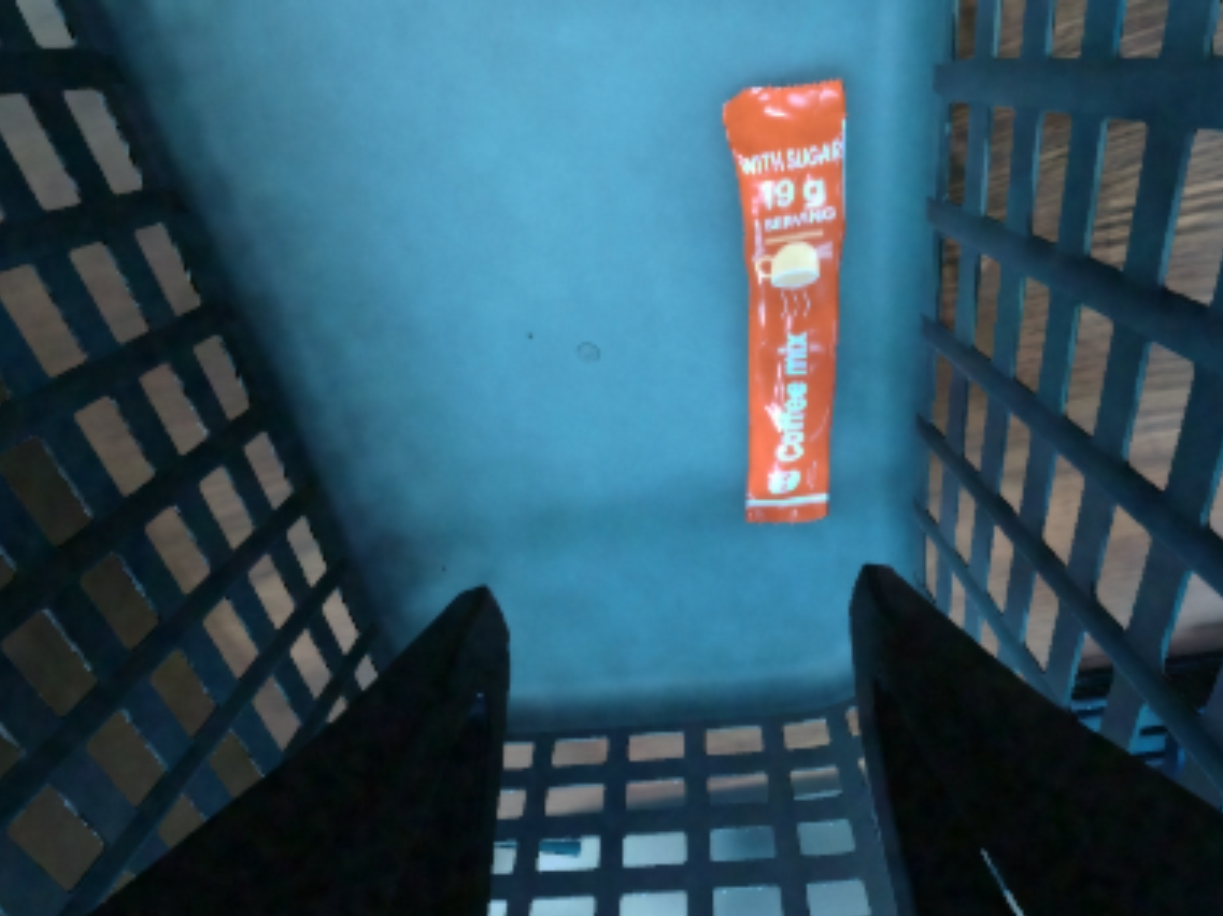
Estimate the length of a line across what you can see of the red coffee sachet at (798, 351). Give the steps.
True span ≈ 15.1 cm
Edge pixels: (783, 91), (808, 521)
Span in pixels = √((808 - 783)² + (521 - 91)²) = 431 px
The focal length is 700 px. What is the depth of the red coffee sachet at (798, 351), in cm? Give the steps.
Depth = focal length · true span / span in pixels = 700 · 15.1 / 431 = 24.5 cm
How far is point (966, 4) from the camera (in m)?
0.219
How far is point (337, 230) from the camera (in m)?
0.234
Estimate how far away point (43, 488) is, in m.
0.294
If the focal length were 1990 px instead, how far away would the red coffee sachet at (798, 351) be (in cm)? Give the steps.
Depth = focal length · true span / span in pixels = 1990 · 15.1 / 431 = 69.7 cm
